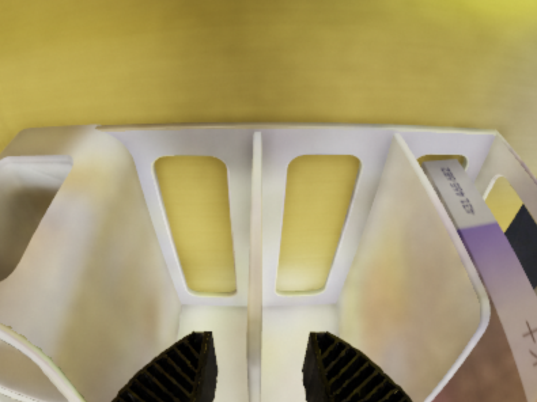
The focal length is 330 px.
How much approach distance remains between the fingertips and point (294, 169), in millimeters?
about 129 mm
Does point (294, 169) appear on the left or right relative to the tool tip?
right
